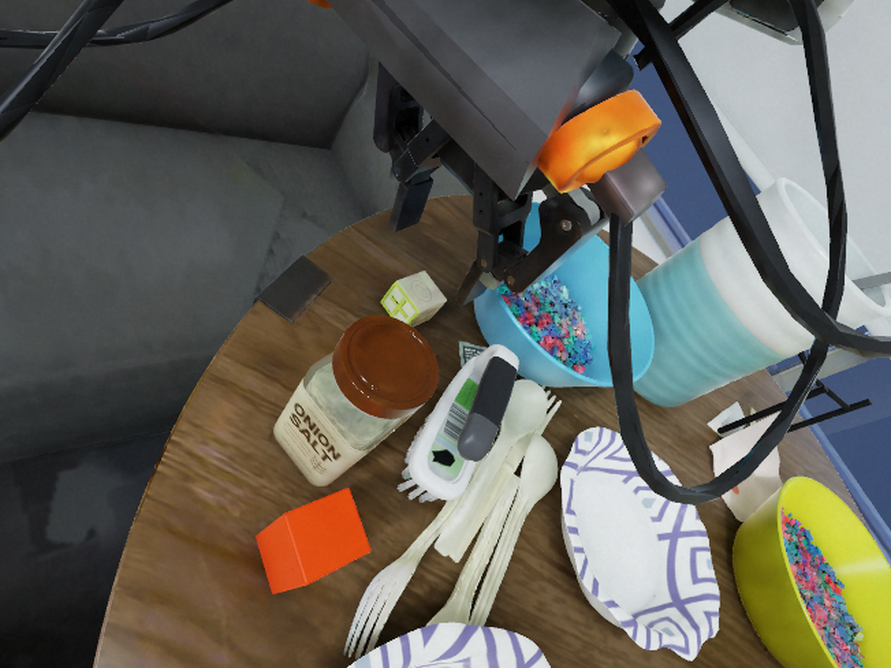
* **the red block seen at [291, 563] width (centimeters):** 2.9
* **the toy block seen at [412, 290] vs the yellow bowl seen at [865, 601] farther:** yellow bowl
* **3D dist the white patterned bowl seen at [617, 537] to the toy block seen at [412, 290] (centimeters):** 24.3
